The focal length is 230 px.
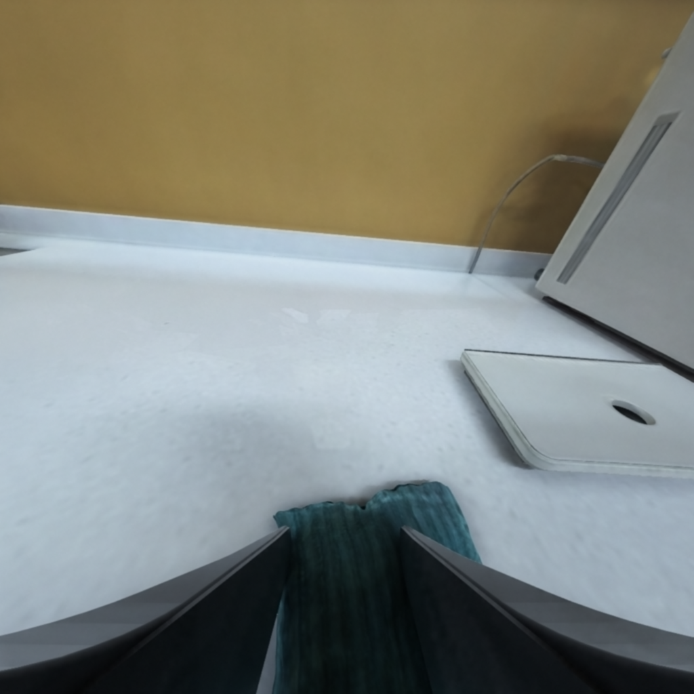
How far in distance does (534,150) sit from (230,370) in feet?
1.973

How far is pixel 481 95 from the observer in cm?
35.9

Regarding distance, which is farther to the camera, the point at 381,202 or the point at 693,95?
the point at 381,202

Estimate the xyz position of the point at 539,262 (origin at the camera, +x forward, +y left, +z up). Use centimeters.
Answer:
(49.2, -42.0, 18.5)

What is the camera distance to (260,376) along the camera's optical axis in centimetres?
18.3

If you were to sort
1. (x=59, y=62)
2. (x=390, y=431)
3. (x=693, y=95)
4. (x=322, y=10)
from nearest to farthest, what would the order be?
(x=390, y=431) → (x=693, y=95) → (x=322, y=10) → (x=59, y=62)

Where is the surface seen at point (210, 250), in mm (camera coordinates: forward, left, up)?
(473, 287, 203)

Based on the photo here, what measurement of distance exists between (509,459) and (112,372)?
29.0cm

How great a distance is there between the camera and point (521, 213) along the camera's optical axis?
45.2 centimetres

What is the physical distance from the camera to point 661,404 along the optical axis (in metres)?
0.157

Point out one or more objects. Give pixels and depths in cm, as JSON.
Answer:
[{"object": "white rectangular slab", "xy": [653, 440], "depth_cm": 13.2}, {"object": "thin grey cord", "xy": [591, 162], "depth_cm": 38.2}]

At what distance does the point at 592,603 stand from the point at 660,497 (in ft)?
0.297

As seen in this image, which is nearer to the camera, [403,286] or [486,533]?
[486,533]

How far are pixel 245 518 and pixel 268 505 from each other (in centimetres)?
1.1

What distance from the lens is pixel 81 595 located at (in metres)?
0.083

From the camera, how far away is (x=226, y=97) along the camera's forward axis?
360 mm

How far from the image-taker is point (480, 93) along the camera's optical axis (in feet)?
1.174

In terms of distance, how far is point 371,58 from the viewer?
0.337m
